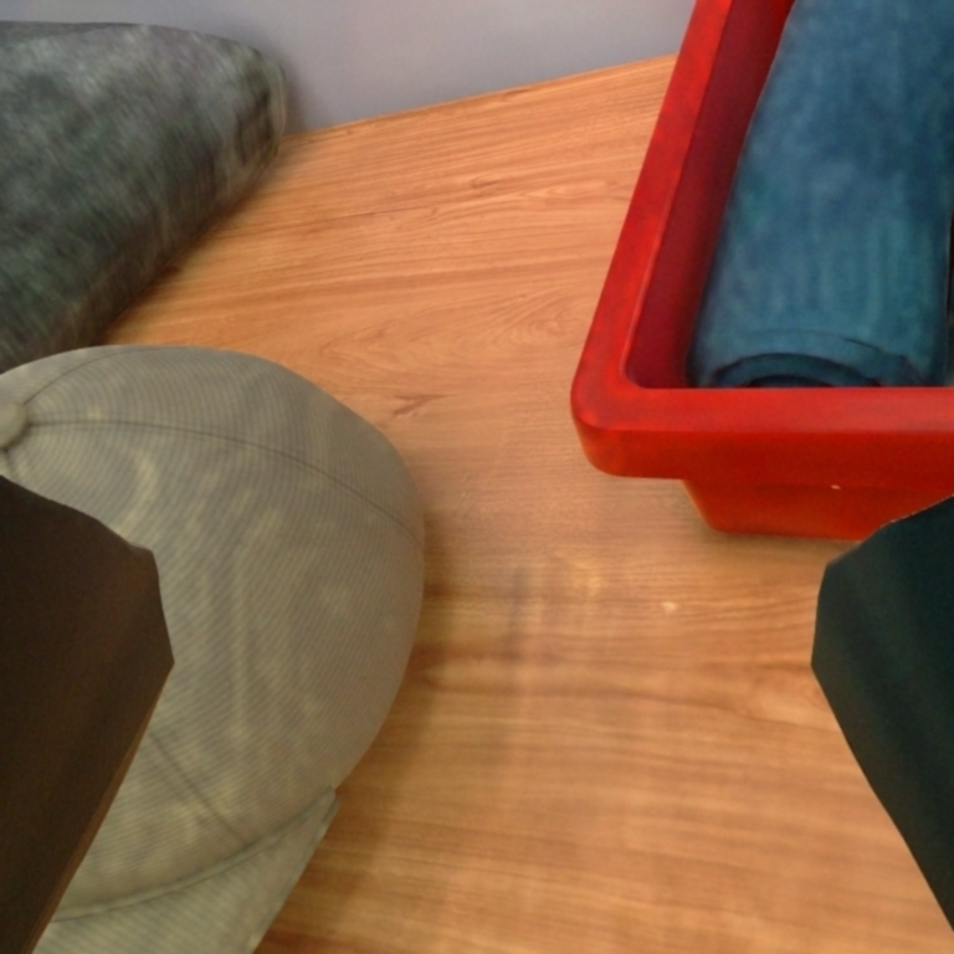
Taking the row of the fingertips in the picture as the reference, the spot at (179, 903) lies below it.
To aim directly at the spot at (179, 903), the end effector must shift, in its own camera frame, down.
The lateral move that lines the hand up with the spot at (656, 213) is 0.053 meters right.
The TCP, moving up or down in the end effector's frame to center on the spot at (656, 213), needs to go 0.015 meters down.
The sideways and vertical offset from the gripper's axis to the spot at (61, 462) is 0.105 meters left and 0.061 meters down.
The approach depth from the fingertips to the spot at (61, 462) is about 0.143 meters.
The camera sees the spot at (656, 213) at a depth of 0.290 meters.
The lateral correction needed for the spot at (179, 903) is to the left.
